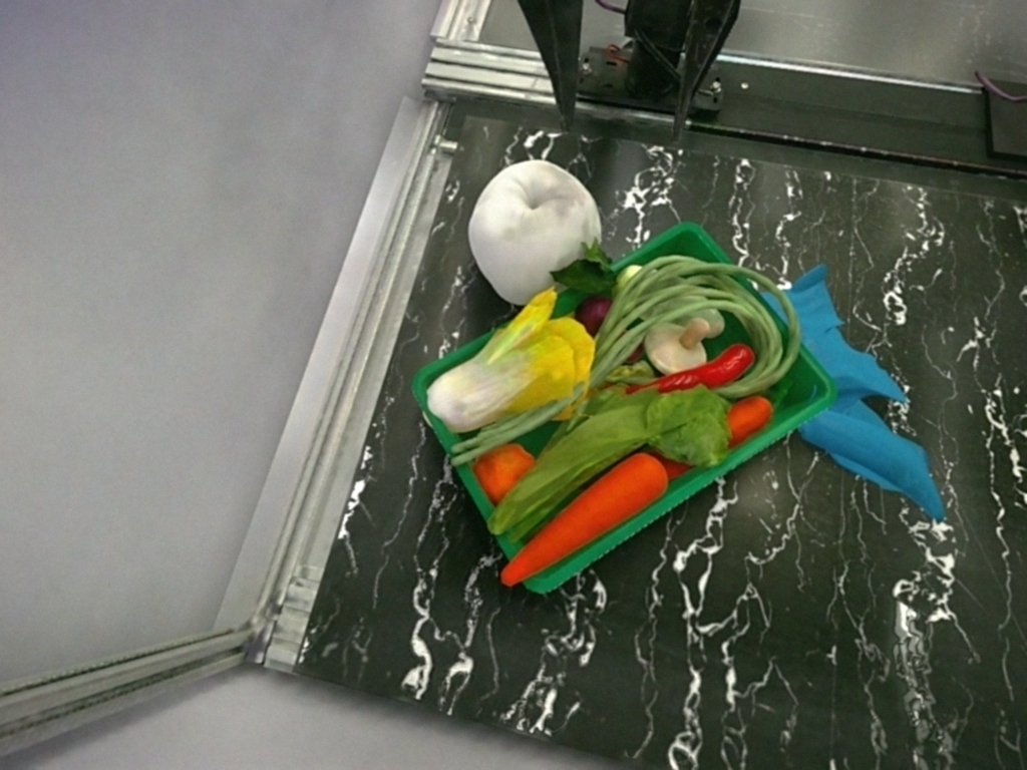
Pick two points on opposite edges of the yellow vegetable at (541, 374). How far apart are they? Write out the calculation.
Physical span ≈ 14.3 cm
Edges: (479, 427), (588, 335)
Span in pixels = √((588 - 479)² + (427 - 335)²) = 143 px
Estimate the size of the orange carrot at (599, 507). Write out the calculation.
Physical span ≈ 17.7 cm
Edges: (501, 578), (661, 464)
Span in pixels = √((661 - 501)² + (578 - 464)²) = 196 px
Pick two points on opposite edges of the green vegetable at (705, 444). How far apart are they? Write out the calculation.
Physical span ≈ 4.8 cm
Edges: (688, 421), (719, 464)
Span in pixels = √((719 - 688)² + (464 - 421)²) = 53 px
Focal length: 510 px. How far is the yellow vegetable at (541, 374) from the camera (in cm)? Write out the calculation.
Depth = focal length × physical span / span in pixels = 510 × 14.3 / 143 = 51.0 cm
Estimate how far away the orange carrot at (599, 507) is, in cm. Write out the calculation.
Depth = focal length × physical span / span in pixels = 510 × 17.7 / 196 = 46.1 cm
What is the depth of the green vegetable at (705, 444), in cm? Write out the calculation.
Depth = focal length × physical span / span in pixels = 510 × 4.8 / 53 = 46.2 cm
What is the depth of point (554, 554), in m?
0.450
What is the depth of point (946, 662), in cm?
48.4
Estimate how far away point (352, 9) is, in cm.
56.2
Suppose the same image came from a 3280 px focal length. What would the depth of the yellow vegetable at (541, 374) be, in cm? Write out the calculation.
Depth = focal length × physical span / span in pixels = 3280 × 14.3 / 143 = 328.0 cm
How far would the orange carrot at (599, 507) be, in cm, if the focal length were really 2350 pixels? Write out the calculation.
Depth = focal length × physical span / span in pixels = 2350 × 17.7 / 196 = 212.2 cm
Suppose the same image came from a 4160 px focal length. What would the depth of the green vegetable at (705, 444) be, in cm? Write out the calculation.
Depth = focal length × physical span / span in pixels = 4160 × 4.8 / 53 = 376.8 cm
